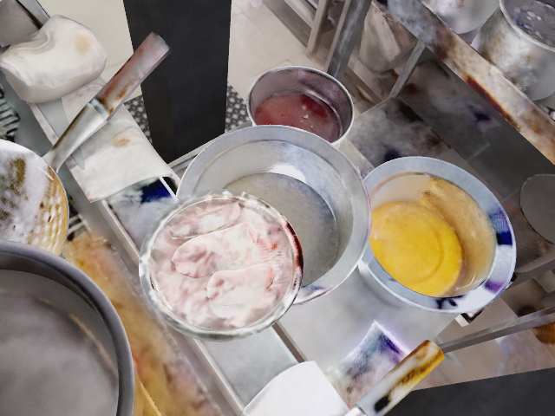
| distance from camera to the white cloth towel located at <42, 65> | 0.528 m |
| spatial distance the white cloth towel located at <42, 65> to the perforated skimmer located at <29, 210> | 0.176 m |
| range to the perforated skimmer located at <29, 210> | 0.545 m |
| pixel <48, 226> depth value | 0.529 m |
